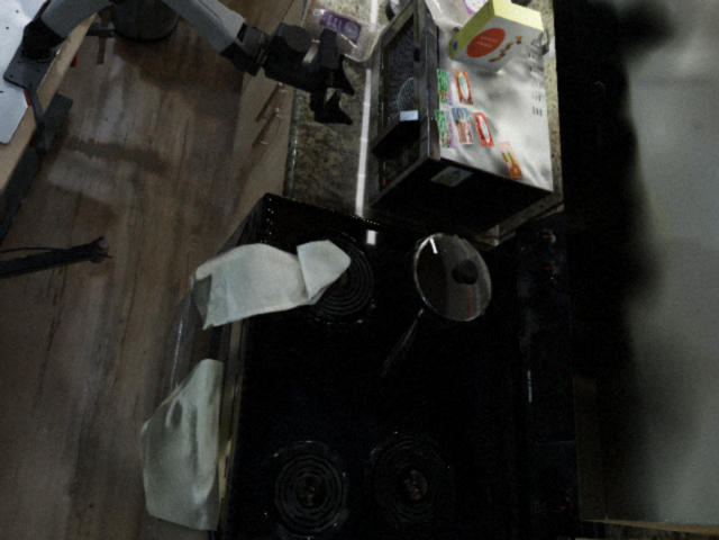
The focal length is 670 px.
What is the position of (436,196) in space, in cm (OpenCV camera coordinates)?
(17.6, -16.9, 153.4)

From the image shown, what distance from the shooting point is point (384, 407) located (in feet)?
4.589

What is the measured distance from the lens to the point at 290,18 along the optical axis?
6.608 ft

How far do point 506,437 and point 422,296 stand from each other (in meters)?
0.355

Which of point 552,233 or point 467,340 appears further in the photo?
point 467,340

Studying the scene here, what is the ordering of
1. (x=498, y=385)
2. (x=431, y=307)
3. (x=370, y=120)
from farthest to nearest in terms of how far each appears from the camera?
(x=370, y=120) > (x=498, y=385) > (x=431, y=307)

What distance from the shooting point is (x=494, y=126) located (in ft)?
4.882

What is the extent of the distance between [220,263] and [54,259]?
0.396 m

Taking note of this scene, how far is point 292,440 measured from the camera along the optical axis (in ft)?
4.222

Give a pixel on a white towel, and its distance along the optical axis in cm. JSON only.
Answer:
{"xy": [298, 279], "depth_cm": 137.5}

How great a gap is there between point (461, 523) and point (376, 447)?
24.6cm

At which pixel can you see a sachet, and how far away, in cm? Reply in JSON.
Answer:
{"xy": [467, 99], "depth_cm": 147.2}

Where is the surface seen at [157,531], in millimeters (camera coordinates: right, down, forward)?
(-514, 666, 1707)

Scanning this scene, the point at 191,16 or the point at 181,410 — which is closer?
the point at 191,16

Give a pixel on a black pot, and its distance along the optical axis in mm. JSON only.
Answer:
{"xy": [404, 278], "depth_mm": 1449}

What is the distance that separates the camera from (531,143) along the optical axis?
152.7 centimetres

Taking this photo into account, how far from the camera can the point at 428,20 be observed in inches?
59.00

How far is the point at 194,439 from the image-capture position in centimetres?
126.5

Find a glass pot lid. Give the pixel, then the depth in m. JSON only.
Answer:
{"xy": [456, 285], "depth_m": 1.443}

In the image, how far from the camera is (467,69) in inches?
59.38

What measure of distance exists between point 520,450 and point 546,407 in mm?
121
